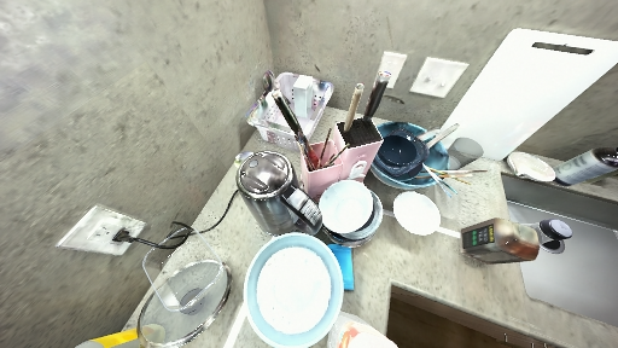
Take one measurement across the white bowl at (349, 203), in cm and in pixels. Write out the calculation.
Real size ≈ 14.4 cm
Edge pixels: (345, 180), (345, 233)
Size in pixels = 233 - 180 = 53 px
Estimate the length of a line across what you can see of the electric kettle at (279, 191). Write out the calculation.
Real size ≈ 12.5 cm
Edge pixels: (250, 210), (298, 181)
Size in pixels = √((298 - 250)² + (210 - 181)²) = 56 px
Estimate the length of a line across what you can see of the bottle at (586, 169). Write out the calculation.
Real size ≈ 8.2 cm
Edge pixels: (581, 154), (590, 178)
Size in pixels = √((590 - 581)² + (178 - 154)²) = 26 px
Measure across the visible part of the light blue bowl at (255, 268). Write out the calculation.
Real size ≈ 21.8 cm
Edge pixels: (243, 290), (344, 290)
Size in pixels = 344 - 243 = 101 px
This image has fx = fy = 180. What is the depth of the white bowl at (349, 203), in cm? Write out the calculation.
Depth = focal length · real size / size in pixels = 180 · 14.4 / 53 = 48.9 cm
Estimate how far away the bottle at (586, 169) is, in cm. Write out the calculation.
Depth = focal length · real size / size in pixels = 180 · 8.2 / 26 = 56.8 cm
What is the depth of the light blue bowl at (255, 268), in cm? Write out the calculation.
Depth = focal length · real size / size in pixels = 180 · 21.8 / 101 = 38.9 cm
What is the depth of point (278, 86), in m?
0.730
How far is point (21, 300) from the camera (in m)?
0.263
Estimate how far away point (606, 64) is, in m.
0.444
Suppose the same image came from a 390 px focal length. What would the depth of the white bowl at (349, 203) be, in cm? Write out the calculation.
Depth = focal length · real size / size in pixels = 390 · 14.4 / 53 = 106.0 cm
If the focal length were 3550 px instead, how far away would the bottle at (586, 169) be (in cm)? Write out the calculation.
Depth = focal length · real size / size in pixels = 3550 · 8.2 / 26 = 1119.6 cm
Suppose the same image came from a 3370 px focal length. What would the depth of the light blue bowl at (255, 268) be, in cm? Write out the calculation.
Depth = focal length · real size / size in pixels = 3370 · 21.8 / 101 = 727.4 cm
